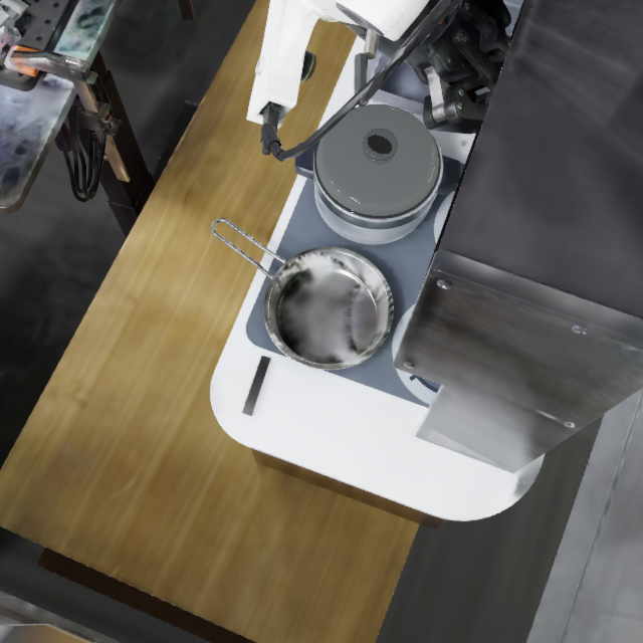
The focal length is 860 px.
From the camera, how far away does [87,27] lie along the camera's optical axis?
103.3cm

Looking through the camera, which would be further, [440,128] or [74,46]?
[74,46]

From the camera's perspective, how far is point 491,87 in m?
0.586

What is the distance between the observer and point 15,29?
0.990 m

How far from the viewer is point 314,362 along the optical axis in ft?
2.653

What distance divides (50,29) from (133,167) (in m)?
0.460

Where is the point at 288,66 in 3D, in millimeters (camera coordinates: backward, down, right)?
(-554, -164, -21)

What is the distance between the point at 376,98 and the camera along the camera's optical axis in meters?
0.908

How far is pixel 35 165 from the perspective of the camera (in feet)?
3.193

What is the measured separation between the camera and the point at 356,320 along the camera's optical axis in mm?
827

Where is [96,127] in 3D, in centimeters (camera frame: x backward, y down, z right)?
(-106.2, -24.1, -27.8)

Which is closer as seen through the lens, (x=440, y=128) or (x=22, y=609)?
(x=440, y=128)

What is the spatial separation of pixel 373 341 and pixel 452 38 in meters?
0.327

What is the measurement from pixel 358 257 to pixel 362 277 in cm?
2.4

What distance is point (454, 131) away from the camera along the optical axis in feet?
1.917

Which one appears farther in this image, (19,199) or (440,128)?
(19,199)

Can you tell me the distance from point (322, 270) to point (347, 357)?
92 millimetres
